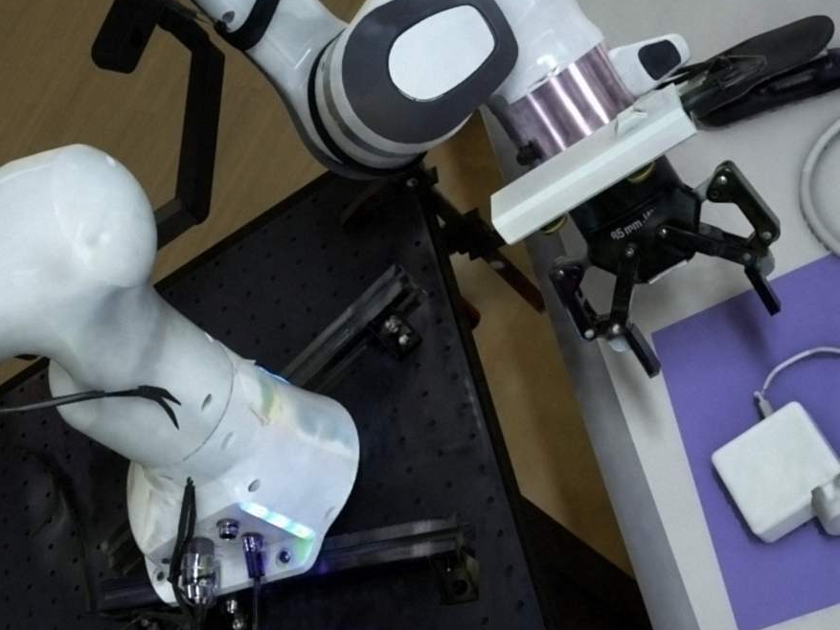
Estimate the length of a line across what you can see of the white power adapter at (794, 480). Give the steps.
Actual size: about 7.4 cm
Endpoints: (743, 514), (836, 454)
Apparent size = sqrt((836 - 743)^2 + (514 - 454)^2) = 111 px
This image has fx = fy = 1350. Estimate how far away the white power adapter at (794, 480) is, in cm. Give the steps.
Distance = focal length * actual size / apparent size = 1350 * 7.4 / 111 = 90.0 cm
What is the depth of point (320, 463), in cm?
103.8
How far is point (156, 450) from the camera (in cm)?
96.0
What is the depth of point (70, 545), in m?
1.277
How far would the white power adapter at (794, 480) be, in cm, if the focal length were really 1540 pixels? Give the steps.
Distance = focal length * actual size / apparent size = 1540 * 7.4 / 111 = 102.7 cm
